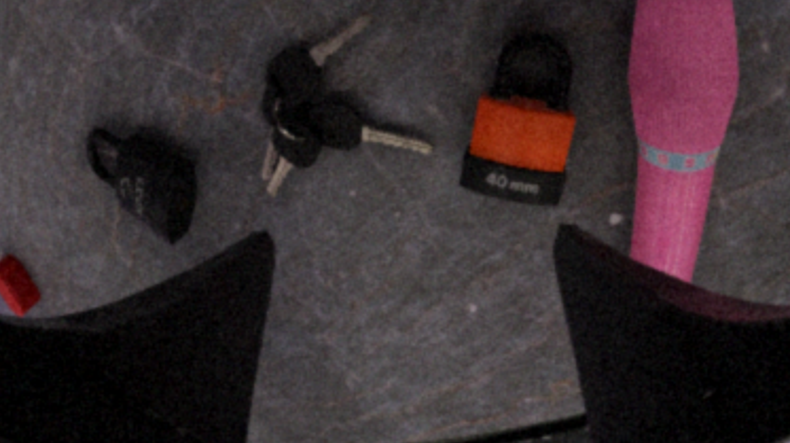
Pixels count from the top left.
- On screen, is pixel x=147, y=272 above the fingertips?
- No.
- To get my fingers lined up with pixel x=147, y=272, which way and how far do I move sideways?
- Around 20.6 centimetres left.
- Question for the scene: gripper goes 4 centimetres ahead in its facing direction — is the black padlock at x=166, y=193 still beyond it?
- Yes.
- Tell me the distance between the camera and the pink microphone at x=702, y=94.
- Depth: 15.1 centimetres.
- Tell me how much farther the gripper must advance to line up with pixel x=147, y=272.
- Estimated 8.1 centimetres.
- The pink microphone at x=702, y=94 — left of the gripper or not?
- No.
